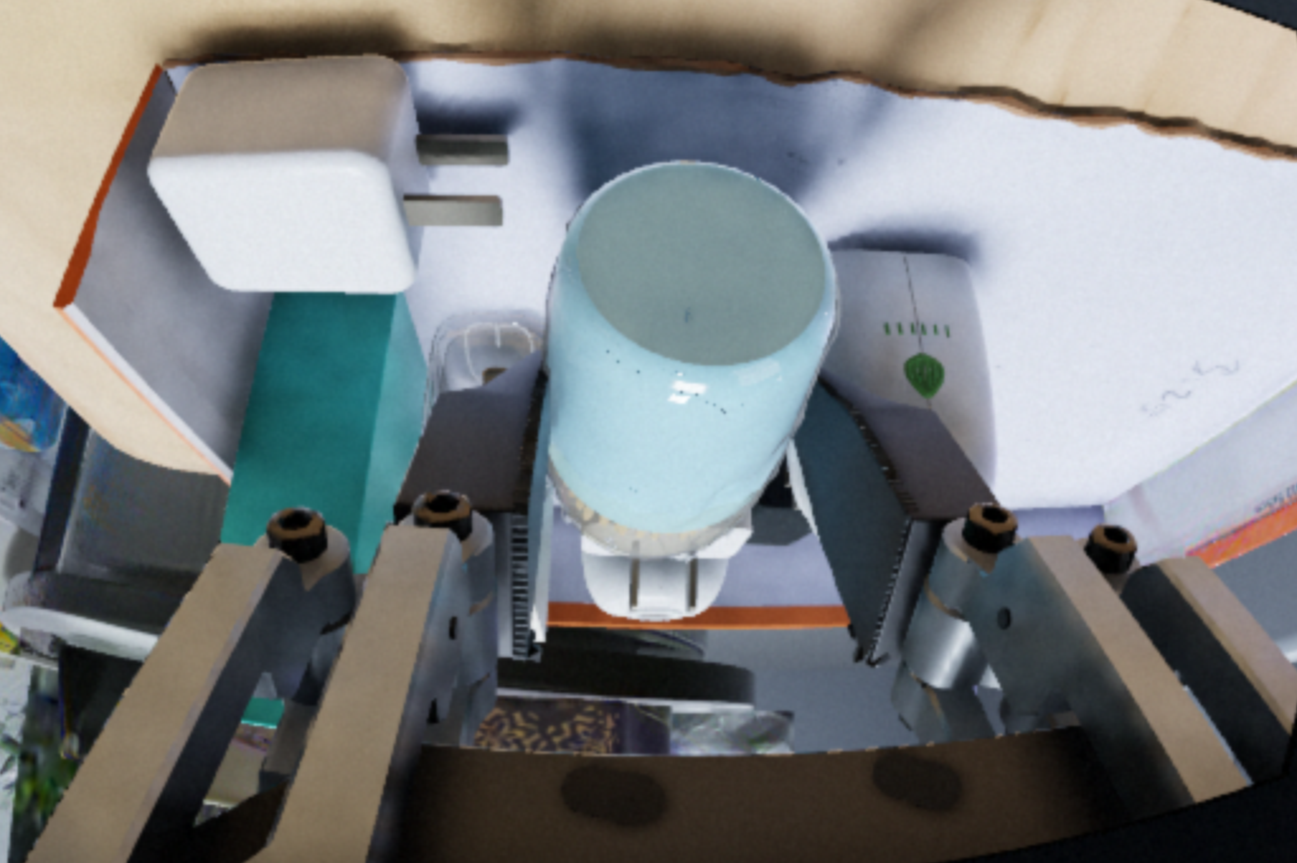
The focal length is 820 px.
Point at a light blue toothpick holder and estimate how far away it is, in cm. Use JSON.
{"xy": [719, 399], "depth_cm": 9.4}
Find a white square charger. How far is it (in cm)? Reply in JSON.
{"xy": [237, 186], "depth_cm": 10.9}
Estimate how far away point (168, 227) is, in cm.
12.6
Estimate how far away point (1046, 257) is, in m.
0.148
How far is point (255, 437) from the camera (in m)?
0.153
